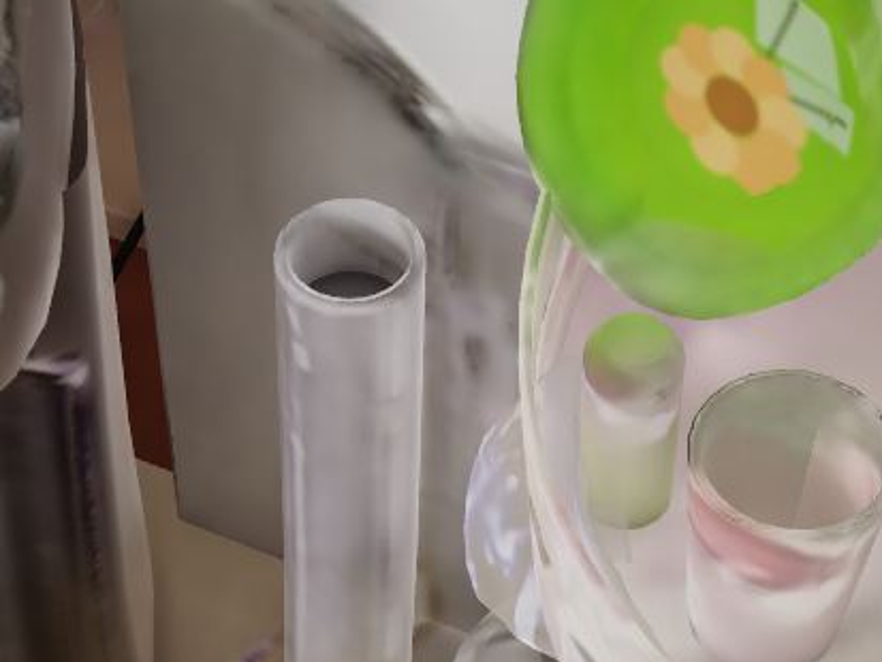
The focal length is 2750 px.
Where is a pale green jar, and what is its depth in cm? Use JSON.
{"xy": [613, 402], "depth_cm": 69.4}
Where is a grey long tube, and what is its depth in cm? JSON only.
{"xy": [355, 660], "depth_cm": 93.3}
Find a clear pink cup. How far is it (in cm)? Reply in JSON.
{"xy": [759, 569], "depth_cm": 66.1}
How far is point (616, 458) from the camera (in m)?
0.711
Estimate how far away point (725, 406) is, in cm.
67.5
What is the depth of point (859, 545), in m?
0.661
